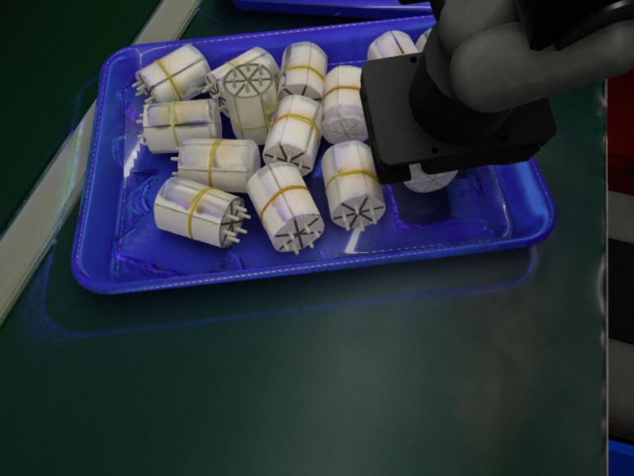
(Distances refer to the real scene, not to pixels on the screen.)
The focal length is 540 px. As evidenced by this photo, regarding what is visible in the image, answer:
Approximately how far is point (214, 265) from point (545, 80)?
0.839 ft

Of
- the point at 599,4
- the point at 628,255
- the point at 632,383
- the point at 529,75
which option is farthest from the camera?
the point at 628,255

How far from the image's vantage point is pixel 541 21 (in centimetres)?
20.7

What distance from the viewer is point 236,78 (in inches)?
16.47

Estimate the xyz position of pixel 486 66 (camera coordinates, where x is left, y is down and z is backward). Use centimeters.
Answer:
(-7.5, -7.5, -23.9)

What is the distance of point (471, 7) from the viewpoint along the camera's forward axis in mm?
245

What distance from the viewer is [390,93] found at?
31.3 centimetres

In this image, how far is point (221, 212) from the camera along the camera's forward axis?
1.229 ft

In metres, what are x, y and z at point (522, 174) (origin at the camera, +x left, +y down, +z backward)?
(-0.153, -0.047, -0.403)

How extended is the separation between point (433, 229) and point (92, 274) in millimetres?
244

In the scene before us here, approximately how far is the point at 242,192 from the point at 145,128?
0.090 meters

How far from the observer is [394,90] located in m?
0.313

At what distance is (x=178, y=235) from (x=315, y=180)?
4.47 inches

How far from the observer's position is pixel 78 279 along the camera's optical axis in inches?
14.27

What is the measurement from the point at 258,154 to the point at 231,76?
6.3cm

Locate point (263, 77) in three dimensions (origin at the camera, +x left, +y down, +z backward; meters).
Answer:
(0.041, -0.123, -0.417)

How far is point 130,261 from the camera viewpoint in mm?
403

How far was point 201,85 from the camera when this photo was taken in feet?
1.548

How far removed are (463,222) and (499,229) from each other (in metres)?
0.026

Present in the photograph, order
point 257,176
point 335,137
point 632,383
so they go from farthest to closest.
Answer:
point 632,383 → point 335,137 → point 257,176

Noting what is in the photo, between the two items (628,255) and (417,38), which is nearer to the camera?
(417,38)

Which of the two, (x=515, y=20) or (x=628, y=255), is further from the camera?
(x=628, y=255)

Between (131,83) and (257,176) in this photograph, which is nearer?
(257,176)
